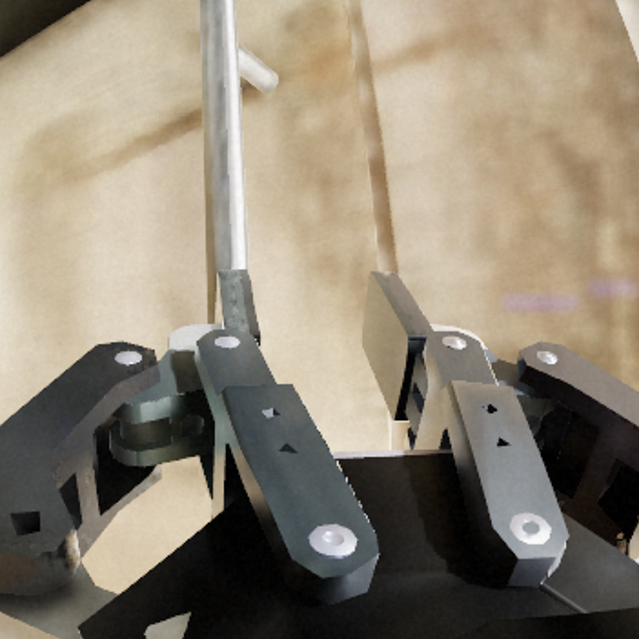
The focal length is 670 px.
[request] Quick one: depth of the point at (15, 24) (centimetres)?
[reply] 30.2 centimetres
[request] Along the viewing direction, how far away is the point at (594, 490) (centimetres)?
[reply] 12.0 centimetres
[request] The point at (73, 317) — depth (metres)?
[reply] 0.253 metres
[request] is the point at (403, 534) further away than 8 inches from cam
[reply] no
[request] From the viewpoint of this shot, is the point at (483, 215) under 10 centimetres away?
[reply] no
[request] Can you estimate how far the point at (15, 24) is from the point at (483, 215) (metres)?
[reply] 0.266 metres
